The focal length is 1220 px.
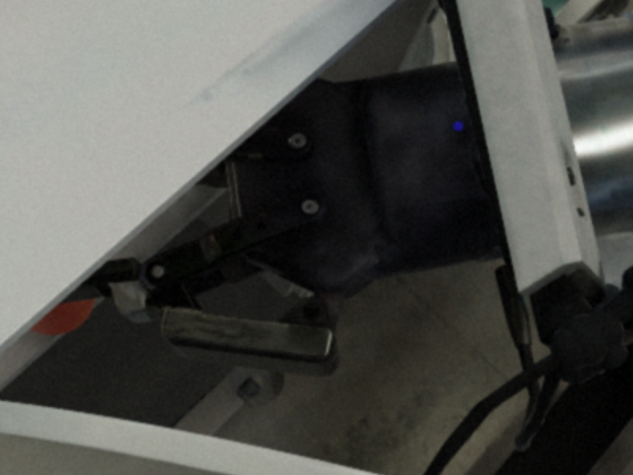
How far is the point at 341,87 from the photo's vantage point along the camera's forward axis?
0.46m

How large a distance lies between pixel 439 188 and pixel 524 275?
86 mm

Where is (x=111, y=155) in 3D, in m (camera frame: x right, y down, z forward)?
(-0.063, -0.025, 0.390)

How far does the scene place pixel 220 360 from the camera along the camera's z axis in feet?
1.45

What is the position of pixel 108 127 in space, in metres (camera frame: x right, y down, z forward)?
(-0.064, -0.034, 0.394)

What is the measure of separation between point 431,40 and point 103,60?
499mm

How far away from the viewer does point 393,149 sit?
0.42 m

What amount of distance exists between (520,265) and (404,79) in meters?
0.12

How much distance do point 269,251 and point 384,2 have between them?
0.317 feet

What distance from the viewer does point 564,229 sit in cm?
33.7

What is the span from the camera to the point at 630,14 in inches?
17.37

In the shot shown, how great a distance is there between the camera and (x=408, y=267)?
43.8 cm

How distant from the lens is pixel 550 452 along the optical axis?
3.788 feet

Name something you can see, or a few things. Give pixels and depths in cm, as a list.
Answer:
- white panel [21,461]: 37.0 cm

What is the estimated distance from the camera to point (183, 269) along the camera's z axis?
0.44 meters
